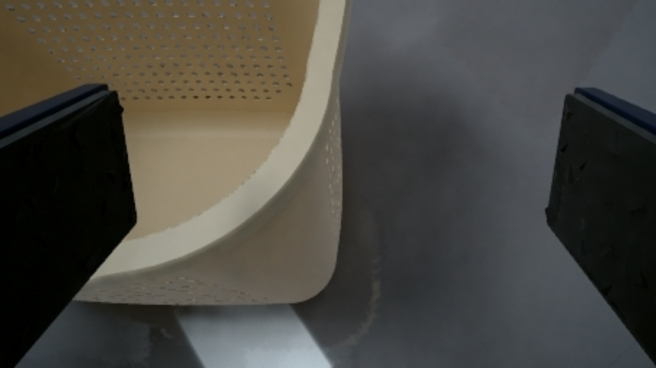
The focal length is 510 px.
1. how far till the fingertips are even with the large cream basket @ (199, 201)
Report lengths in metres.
About 0.351m, forward only.
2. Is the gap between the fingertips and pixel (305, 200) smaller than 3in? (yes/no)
No.
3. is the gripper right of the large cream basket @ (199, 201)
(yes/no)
Yes.
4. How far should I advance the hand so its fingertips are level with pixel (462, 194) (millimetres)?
I'd say 343mm.
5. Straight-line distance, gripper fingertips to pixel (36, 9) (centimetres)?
Around 37.3cm to pixel (36, 9).
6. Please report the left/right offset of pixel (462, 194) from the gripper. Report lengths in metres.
Best guess: 0.103m right.
